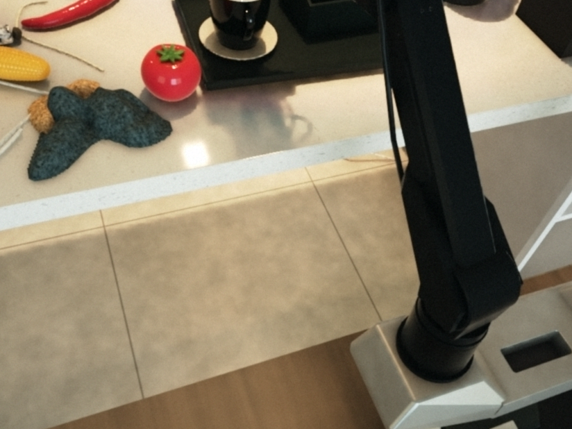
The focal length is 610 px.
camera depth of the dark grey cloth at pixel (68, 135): 0.761 m
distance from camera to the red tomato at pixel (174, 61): 0.805 m
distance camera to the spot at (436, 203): 0.566 m
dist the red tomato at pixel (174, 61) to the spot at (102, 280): 0.895 m
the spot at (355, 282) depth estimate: 1.624 m
